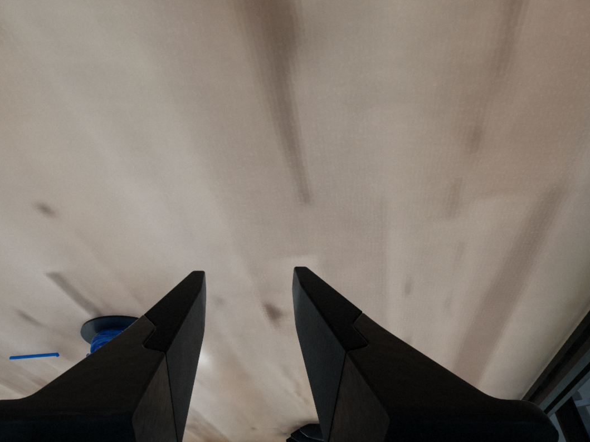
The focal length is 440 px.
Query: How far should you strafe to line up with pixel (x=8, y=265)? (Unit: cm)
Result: Left by 14.6 centimeters
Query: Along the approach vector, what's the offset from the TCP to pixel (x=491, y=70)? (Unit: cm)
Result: 5.8 centimeters
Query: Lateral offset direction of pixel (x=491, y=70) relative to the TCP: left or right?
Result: Right
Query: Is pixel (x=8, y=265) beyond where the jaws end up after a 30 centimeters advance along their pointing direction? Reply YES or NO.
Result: NO
